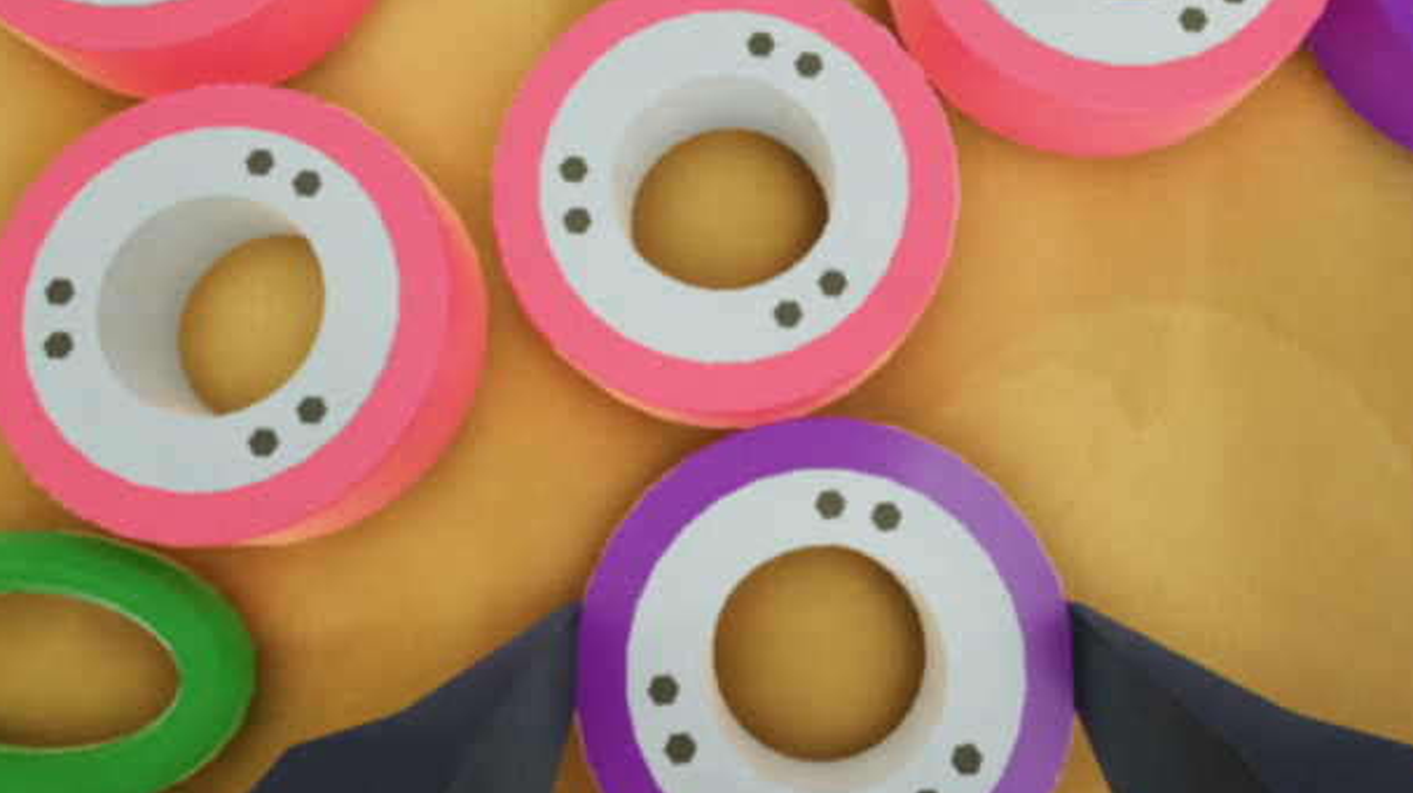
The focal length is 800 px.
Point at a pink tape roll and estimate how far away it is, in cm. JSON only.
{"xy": [780, 331], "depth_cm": 8.7}
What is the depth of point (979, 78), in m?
0.094
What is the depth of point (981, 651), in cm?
8.3
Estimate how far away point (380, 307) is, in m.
0.087
